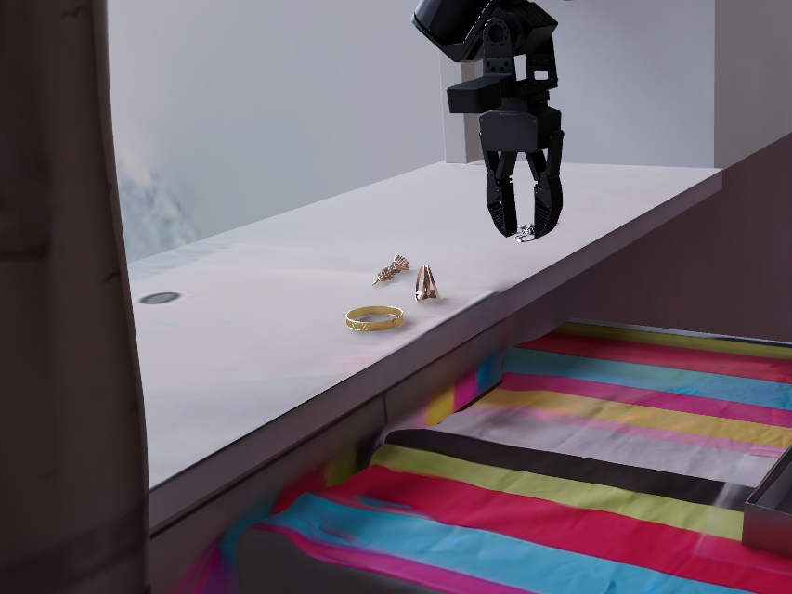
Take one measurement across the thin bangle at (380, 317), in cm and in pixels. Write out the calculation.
Real span ≈ 6.0 cm
Opposite edges: (346, 321), (402, 316)
Span in pixels = √((402 - 346)² + (321 - 316)²) = 56 px
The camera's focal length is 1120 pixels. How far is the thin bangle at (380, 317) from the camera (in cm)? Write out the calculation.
Distance = focal length · real span / span in pixels = 1120 · 6.0 / 56 = 120.0 cm
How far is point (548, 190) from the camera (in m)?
1.30
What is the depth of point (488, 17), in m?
1.27
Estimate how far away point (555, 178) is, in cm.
131.5
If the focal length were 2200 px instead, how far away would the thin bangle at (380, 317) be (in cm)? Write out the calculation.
Distance = focal length · real span / span in pixels = 2200 · 6.0 / 56 = 235.7 cm
